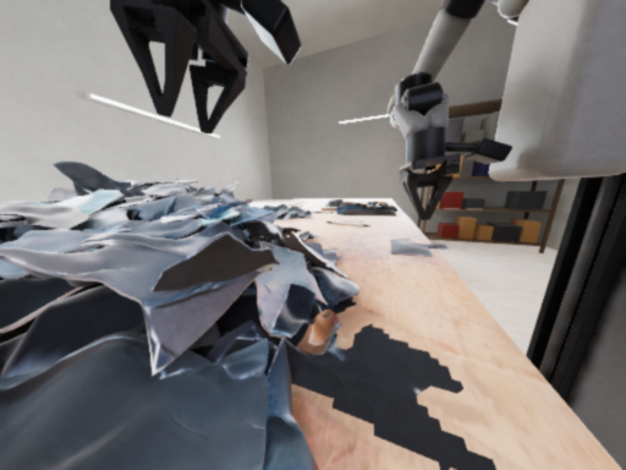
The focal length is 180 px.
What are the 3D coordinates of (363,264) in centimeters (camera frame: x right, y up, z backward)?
(7.3, -4.3, -26.1)

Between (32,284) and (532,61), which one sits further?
(532,61)

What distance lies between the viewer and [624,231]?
25.3cm

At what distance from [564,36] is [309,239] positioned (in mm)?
442

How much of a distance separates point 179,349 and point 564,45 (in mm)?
476

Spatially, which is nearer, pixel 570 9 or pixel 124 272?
pixel 124 272

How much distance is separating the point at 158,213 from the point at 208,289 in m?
0.219

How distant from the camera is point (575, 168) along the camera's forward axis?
230 mm

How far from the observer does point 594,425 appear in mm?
306

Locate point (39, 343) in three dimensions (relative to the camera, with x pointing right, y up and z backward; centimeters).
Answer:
(-10.8, -4.3, -7.2)

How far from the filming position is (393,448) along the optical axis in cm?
7.6

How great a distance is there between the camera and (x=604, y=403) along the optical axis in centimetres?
29.5

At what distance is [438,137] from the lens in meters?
0.283

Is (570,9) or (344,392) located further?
(570,9)

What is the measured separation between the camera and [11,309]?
9.2cm

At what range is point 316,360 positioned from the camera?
4.33 inches

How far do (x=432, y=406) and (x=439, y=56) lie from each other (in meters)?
0.720
